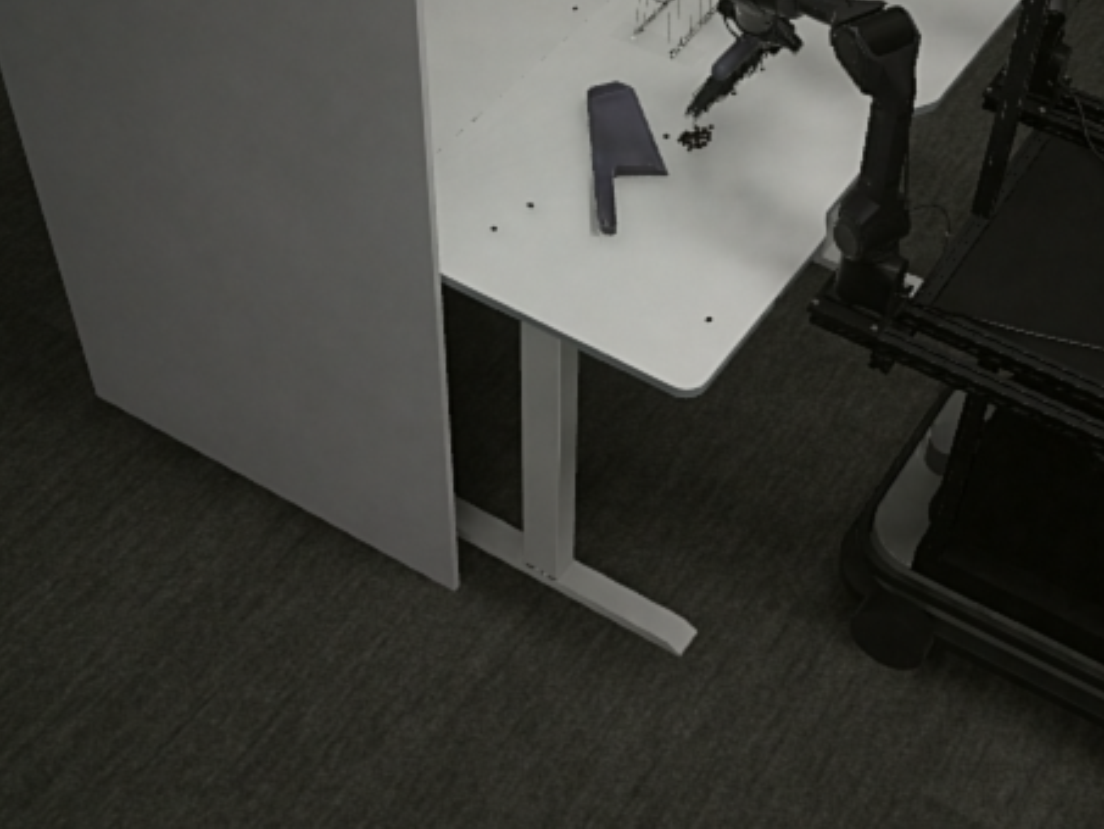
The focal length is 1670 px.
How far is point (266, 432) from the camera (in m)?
2.97
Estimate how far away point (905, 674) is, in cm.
291.4
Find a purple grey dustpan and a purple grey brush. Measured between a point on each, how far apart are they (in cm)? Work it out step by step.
Purple grey dustpan: pixel (615, 137), depth ≈ 267.8 cm
Purple grey brush: pixel (725, 74), depth ≈ 249.9 cm
Gap in the image plane ≈ 18.2 cm
Depth gap = 267.8 − 249.9 = 17.9 cm
Distance = √(gap in the image plane² + depth gap²) = √(18.2² + 17.9²) = 25.5 cm
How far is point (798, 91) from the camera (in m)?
2.79
